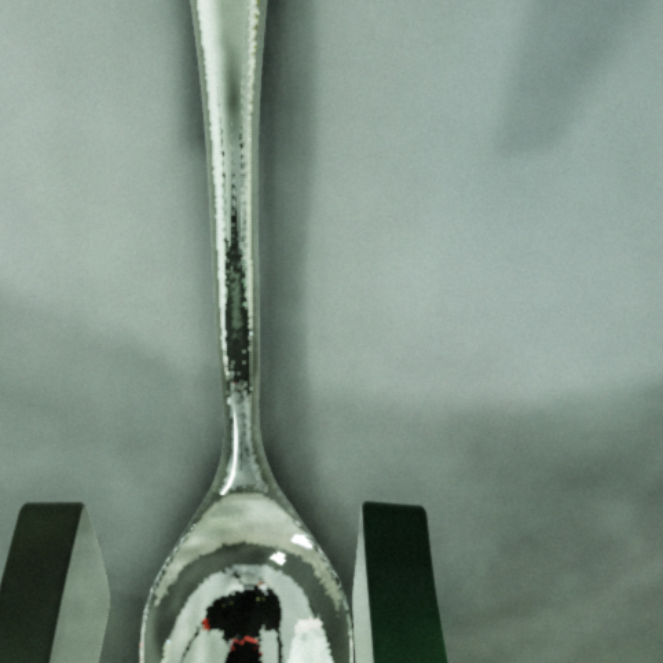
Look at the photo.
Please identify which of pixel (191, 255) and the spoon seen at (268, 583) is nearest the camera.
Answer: pixel (191, 255)
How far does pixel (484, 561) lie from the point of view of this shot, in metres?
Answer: 0.147 metres
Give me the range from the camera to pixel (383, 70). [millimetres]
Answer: 107 millimetres
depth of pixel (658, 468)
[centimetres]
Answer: 13.7 centimetres
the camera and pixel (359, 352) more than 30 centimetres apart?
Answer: no
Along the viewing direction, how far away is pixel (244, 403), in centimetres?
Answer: 11.6 centimetres
